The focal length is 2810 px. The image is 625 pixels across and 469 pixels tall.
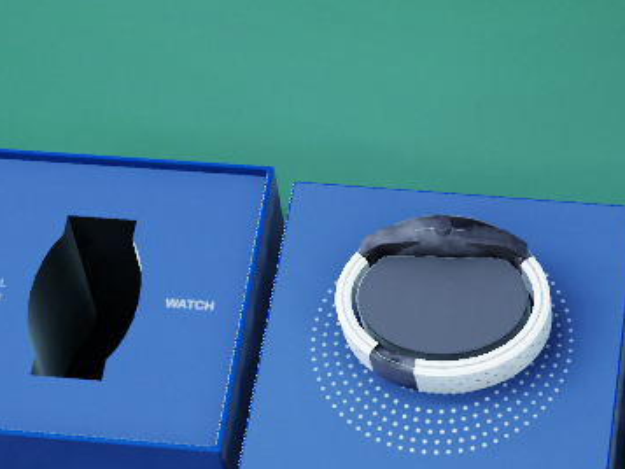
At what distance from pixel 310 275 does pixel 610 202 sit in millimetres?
155

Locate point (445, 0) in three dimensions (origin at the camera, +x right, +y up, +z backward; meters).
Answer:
(0.055, 0.096, -1.161)

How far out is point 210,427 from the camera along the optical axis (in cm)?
97.4

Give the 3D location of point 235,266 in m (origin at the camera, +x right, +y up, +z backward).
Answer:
(-0.028, -0.012, -1.010)

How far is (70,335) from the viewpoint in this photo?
1066mm

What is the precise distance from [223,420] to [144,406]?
3.0 cm

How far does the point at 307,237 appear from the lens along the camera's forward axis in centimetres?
100.9

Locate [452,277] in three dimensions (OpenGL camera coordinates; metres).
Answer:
(0.048, -0.015, -0.959)

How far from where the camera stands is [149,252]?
1.017m

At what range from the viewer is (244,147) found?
1129mm

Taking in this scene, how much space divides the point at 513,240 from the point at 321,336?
0.079m

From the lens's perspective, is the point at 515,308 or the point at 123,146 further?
the point at 123,146

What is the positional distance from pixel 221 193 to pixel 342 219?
0.159 feet

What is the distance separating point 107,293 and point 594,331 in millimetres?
201

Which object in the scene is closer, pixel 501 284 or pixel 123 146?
pixel 501 284

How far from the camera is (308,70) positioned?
45.18 inches

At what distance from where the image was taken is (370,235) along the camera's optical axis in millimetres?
963

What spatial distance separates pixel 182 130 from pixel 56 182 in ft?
0.357

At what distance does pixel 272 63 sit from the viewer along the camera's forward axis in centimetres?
115.1

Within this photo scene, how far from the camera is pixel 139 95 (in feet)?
3.769

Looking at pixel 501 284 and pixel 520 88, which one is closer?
pixel 501 284
